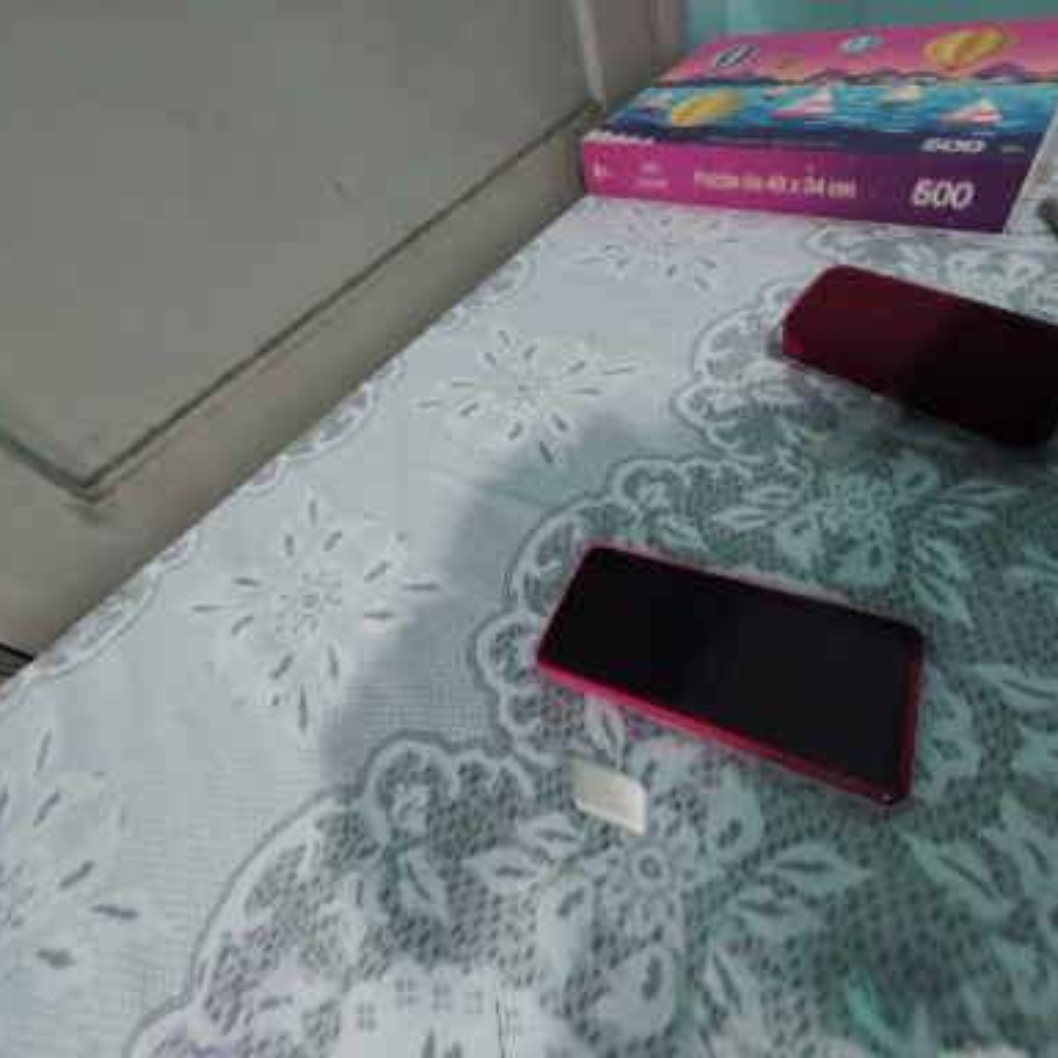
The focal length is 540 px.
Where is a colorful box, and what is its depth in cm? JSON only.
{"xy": [800, 152], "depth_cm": 45.0}
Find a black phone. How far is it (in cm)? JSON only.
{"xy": [690, 670], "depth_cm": 25.4}
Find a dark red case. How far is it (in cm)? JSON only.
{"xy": [894, 359], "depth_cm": 31.6}
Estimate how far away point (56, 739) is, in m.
0.320
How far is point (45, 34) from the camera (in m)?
0.285
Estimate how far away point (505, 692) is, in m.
0.279
